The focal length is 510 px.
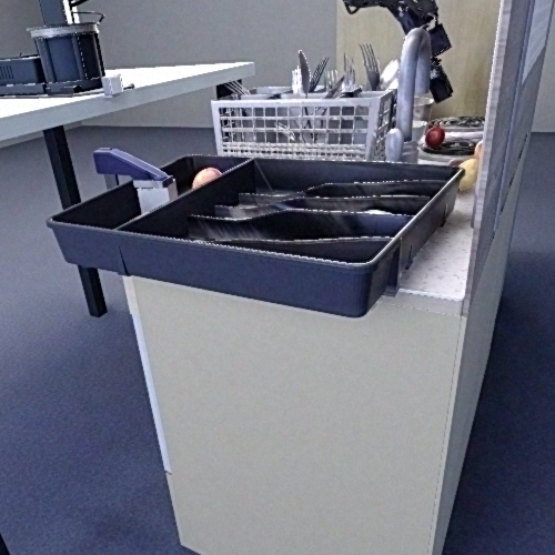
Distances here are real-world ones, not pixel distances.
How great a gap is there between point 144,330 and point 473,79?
33.21 inches

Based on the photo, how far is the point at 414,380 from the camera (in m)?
0.497

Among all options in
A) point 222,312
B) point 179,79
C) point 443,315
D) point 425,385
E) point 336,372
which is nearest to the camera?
point 443,315

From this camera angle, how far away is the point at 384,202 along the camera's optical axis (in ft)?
1.774

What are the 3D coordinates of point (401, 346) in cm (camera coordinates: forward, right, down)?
(48.8, 11.5, 6.6)

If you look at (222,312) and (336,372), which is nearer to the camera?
(336,372)

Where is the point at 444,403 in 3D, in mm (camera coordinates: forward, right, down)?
(493, 157, 121)

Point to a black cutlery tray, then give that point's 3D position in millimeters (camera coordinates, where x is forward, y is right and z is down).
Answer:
(308, 241), at (467, 27, -32)

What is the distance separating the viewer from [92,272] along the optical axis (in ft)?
4.941

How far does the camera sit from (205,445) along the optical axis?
691mm

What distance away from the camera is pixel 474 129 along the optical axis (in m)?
0.975

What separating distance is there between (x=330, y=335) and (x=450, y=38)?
810mm

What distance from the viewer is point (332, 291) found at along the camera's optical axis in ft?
1.341

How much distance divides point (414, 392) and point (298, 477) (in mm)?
219

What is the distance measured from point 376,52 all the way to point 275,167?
573mm

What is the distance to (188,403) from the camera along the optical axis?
669mm

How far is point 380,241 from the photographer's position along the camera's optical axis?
0.436 m

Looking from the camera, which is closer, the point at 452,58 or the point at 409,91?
the point at 409,91

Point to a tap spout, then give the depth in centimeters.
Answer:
[417,79], 72.8 centimeters
